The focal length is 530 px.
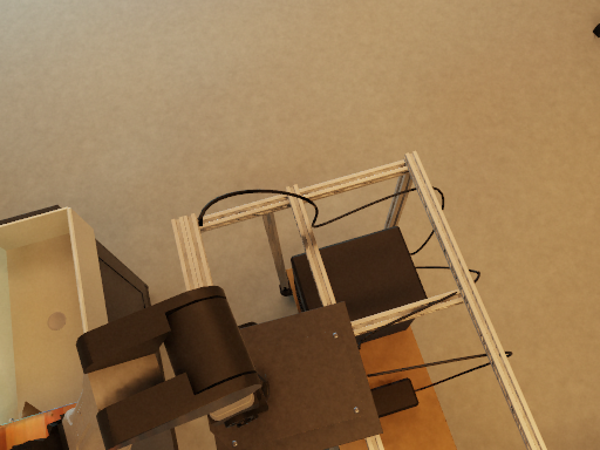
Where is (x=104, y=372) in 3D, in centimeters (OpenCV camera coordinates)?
(-15.8, 11.9, 43.1)

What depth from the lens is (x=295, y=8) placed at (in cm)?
180.2

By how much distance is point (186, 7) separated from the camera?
1822 mm

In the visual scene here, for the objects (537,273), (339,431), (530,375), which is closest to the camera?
(339,431)

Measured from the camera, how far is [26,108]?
5.539 ft

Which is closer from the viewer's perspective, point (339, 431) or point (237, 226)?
point (339, 431)

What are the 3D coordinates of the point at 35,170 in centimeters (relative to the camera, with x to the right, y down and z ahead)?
(-79.7, -16.4, 160.1)

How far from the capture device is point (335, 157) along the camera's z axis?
5.182 ft

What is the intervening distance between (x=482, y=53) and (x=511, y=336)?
0.905 m

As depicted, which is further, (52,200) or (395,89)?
(395,89)

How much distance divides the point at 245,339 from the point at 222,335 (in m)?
0.364

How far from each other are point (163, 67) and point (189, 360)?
149.6 cm

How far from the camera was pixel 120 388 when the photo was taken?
43.0cm

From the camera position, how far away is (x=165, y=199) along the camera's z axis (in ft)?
5.078

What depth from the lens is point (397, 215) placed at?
1.111 metres

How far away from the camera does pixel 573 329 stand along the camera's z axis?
136.4 centimetres

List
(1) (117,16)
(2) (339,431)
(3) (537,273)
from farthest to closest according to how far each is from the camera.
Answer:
(1) (117,16) → (3) (537,273) → (2) (339,431)

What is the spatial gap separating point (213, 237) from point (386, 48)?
0.832 metres

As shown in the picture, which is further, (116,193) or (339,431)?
(116,193)

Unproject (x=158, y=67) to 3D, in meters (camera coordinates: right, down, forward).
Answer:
(-0.460, -0.513, 1.730)

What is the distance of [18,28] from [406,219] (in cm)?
145.7

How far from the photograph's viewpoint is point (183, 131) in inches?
64.31

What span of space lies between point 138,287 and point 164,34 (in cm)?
91.4
